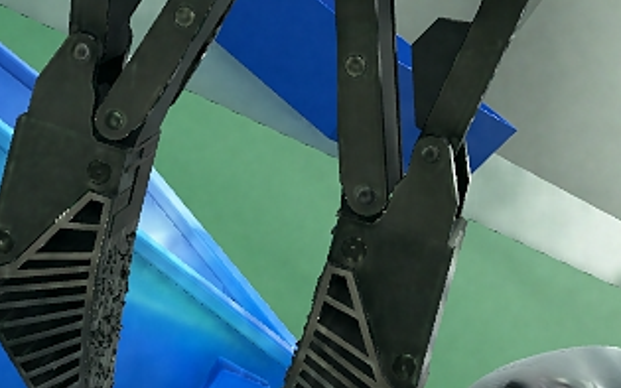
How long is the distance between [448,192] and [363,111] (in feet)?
0.075

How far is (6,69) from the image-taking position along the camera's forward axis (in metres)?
0.655

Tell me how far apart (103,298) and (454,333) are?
29.86 inches

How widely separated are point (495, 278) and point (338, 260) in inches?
42.44

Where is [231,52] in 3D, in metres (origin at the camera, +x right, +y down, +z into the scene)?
(-0.064, -0.115, 1.605)

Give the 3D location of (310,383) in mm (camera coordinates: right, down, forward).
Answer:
(0, 38, 400)

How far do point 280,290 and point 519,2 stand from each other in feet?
1.919

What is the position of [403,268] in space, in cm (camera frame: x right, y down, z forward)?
(1.8, 1.5, 39.1)

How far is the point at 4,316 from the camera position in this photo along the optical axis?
41.5cm

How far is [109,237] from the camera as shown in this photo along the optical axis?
1.316 ft

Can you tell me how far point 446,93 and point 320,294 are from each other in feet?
0.154

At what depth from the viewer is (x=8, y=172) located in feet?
1.317

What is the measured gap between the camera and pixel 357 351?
39.5 centimetres

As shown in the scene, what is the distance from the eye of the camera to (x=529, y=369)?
2.633 feet

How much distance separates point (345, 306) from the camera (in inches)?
15.49

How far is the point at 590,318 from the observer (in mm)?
1612

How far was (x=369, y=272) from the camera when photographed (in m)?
0.392
